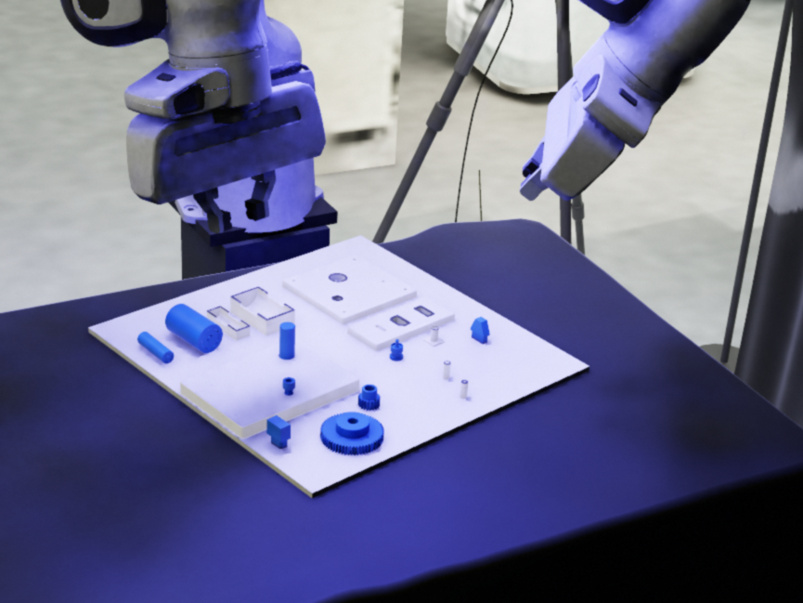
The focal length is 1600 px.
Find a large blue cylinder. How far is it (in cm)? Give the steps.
Location: (211, 334)
Opposite edges: (168, 312), (219, 344)
Size in the image = √((219 − 168)² + (344 − 312)²) = 60 px
Actual size ≈ 6.6 cm
Depth = focal length × actual size / size in the image = 1600 × 6.6 / 60 = 176.0 cm
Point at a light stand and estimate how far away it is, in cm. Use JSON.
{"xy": [469, 50], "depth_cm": 276.5}
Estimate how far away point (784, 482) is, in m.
1.59
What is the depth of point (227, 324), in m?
1.72
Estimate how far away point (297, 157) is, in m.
1.51
